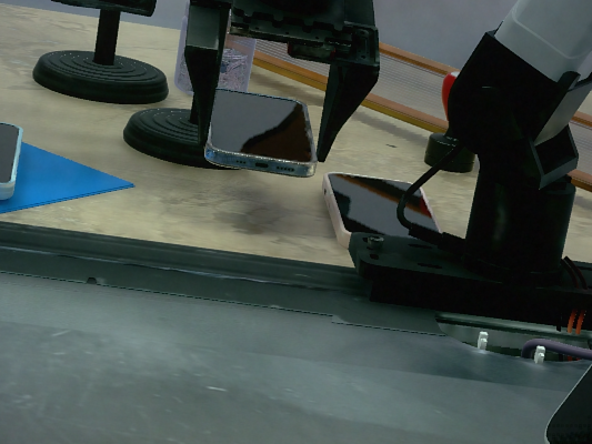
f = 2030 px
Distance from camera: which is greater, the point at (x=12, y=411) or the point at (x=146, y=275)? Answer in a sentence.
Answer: The point at (x=146, y=275), it's more distant.
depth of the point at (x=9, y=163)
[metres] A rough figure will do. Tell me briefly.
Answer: Approximately 1.4 metres.
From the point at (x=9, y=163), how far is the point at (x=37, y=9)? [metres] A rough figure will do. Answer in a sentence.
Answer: I get 0.6 metres.
